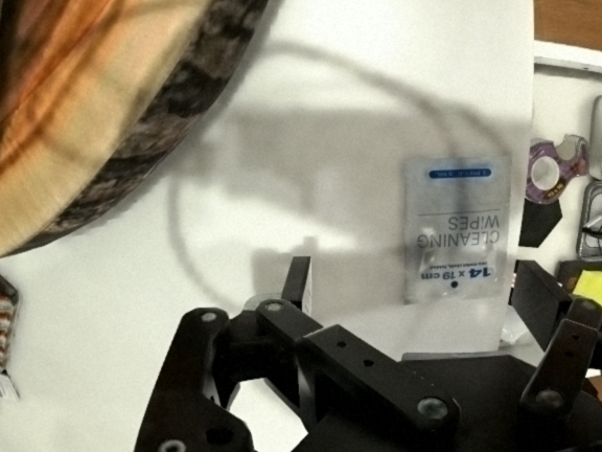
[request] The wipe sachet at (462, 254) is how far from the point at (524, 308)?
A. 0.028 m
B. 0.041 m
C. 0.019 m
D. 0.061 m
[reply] D
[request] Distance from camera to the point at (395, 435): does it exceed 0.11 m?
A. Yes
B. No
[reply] B
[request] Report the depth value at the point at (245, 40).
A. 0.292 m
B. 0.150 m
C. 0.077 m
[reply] B
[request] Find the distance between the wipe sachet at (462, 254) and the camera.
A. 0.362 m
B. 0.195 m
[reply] B
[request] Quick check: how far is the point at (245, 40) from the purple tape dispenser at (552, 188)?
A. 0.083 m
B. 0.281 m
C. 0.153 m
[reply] B
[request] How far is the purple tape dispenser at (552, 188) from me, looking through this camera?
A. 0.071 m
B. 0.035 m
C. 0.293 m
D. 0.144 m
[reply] C
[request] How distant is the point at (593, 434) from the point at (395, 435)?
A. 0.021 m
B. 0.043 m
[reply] B
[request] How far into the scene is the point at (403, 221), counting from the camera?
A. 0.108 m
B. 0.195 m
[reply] B
